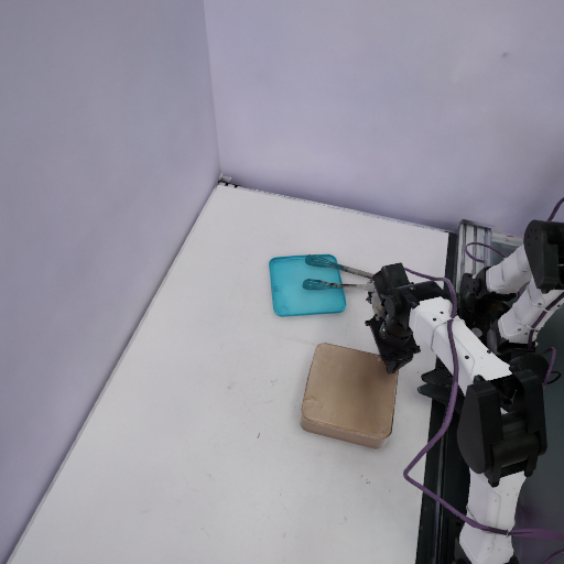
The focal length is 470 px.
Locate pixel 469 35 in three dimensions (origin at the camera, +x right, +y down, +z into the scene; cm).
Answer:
(39.7, -52.1, 99.5)

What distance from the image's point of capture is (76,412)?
96.7 cm

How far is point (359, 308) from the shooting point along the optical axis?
3.903ft

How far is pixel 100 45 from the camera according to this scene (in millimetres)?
761

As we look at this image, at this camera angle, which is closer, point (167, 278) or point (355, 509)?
point (355, 509)

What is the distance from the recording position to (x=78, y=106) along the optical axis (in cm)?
74.3

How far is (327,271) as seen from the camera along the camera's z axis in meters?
1.254

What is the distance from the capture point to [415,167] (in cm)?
128.5

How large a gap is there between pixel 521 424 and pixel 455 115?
0.797m

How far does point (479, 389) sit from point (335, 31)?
0.853 meters

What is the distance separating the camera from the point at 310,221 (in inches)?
53.86

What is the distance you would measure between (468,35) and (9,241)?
96.6cm

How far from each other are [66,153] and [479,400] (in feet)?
2.293

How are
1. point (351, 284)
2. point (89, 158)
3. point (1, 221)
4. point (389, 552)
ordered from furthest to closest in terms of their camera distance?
point (351, 284), point (389, 552), point (89, 158), point (1, 221)

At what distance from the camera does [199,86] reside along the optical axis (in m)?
1.177

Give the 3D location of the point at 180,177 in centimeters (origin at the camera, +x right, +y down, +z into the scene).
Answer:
(-25.8, -26.4, 119.1)

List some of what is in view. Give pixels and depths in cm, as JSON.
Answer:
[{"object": "brown box", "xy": [327, 431], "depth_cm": 96.5}, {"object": "beige box lid", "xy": [346, 405], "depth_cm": 96.5}]

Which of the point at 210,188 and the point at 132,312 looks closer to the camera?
the point at 132,312
